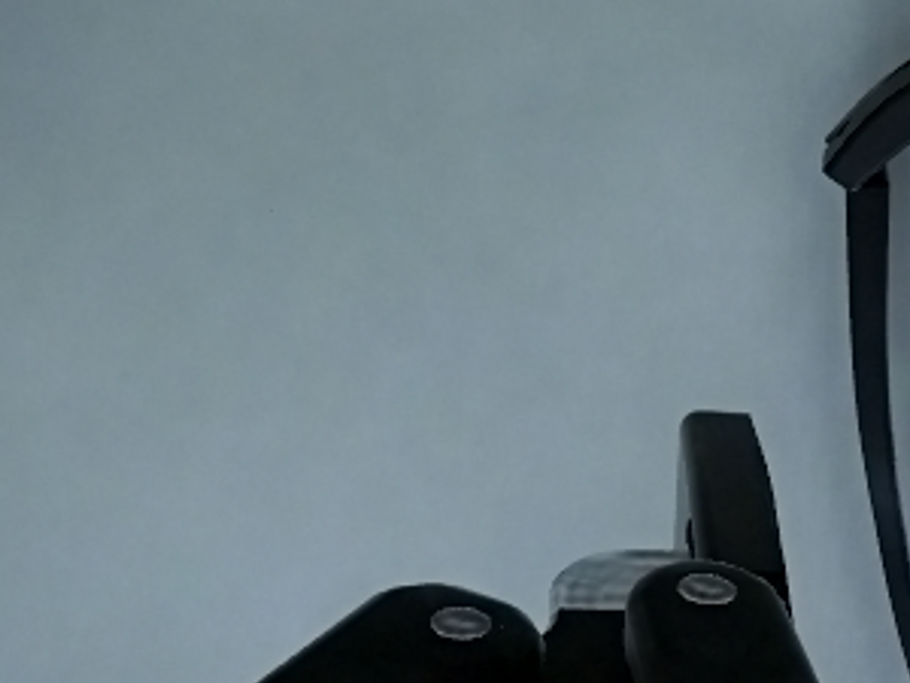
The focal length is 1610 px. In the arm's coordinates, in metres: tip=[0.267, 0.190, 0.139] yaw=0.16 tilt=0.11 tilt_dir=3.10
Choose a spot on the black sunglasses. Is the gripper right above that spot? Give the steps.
Black sunglasses: at (899, 107)
Spot straight below the gripper: (832, 313)
Gap right in the image ~ 0.004 m
Gap up in the image ~ 0.036 m
Image right, in the arm's axes = (cos(yaw), sin(yaw)) = (cos(0.16), sin(0.16)) = (0.987, 0.159)
Image up, in the arm's axes = (-sin(yaw), cos(yaw)) = (-0.159, 0.987)
Move = gap right * image right + gap up * image up = 0.004 * (0.987, 0.159) + 0.036 * (-0.159, 0.987) = (-0.002, 0.036) m
Target = tip + move = (0.267, 0.190) + (-0.002, 0.036) = (0.265, 0.226) m
Length of the move = sqrt((-0.002)**2 + 0.036**2) = 0.036 m
Lined up (within 0.02 m)? 0.036 >= 0.02, so no
